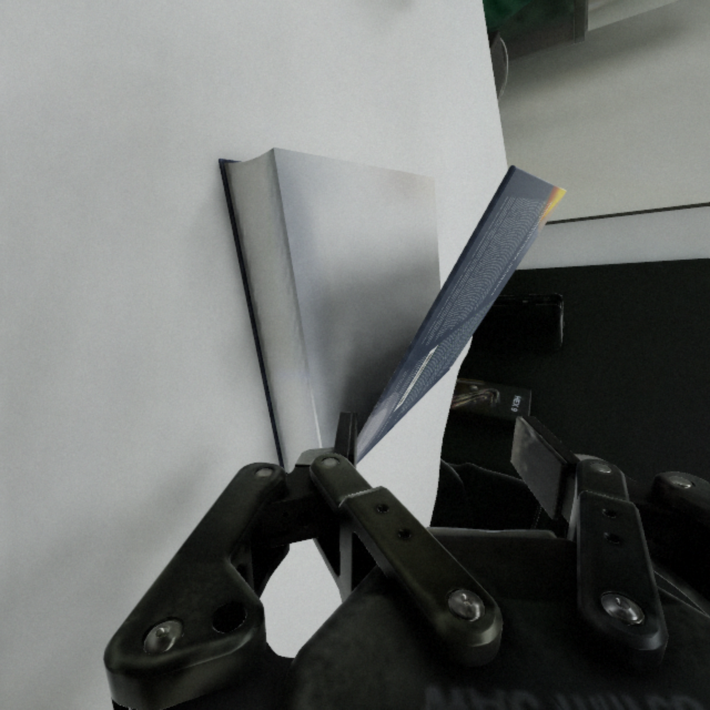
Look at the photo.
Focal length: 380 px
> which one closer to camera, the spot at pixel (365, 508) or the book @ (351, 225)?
The spot at pixel (365, 508)
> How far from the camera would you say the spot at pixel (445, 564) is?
7.1 cm
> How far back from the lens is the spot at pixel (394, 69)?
38.6 cm
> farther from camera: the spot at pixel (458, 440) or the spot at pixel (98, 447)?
The spot at pixel (458, 440)
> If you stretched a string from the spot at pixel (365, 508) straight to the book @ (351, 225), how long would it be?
20.9 cm
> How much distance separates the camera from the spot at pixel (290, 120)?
26.3 cm
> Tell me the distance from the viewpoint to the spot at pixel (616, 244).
110.0 cm
